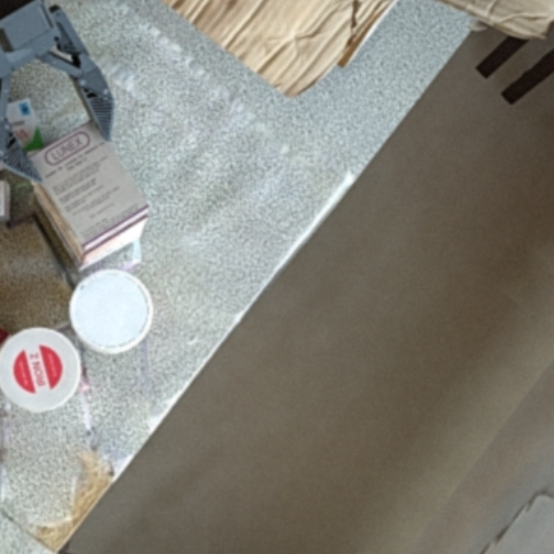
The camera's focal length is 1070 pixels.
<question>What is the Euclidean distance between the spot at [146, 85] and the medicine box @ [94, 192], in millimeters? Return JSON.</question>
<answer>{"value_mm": 223}</answer>
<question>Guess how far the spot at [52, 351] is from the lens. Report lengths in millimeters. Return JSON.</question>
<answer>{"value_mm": 1023}</answer>
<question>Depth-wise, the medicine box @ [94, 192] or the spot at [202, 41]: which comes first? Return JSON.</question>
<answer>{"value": "medicine box @ [94, 192]"}</answer>
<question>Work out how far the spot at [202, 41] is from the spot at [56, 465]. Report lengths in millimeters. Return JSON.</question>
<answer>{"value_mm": 488}</answer>
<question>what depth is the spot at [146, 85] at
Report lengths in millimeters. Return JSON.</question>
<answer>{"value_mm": 1171}</answer>
